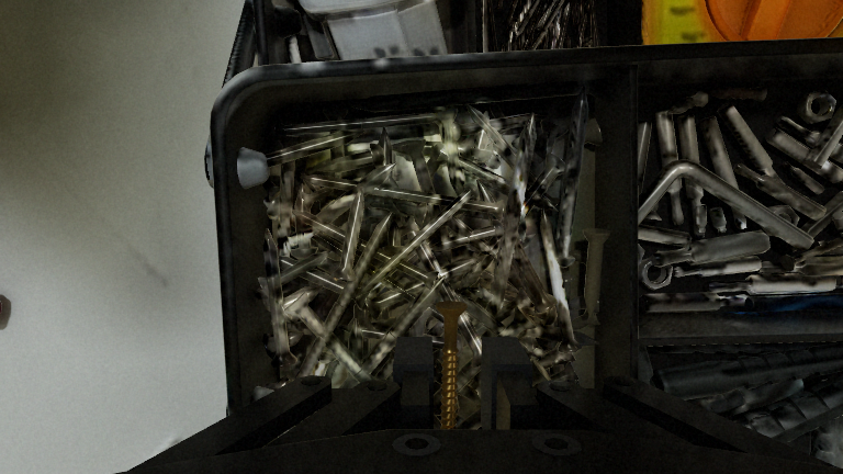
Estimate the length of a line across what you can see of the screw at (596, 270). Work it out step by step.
Actual span ≈ 1.6 cm
Edge pixels: (596, 228), (596, 303)
Span in pixels = 303 − 228 = 75 px
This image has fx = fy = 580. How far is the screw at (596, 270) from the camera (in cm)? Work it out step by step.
Distance from the camera = focal length × actual span / span in pixels = 580 × 1.6 / 75 = 12.4 cm
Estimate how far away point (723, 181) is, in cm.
12.6
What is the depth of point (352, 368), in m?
0.123
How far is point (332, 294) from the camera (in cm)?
13.2
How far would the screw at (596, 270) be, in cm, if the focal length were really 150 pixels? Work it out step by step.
Distance from the camera = focal length × actual span / span in pixels = 150 × 1.6 / 75 = 3.2 cm
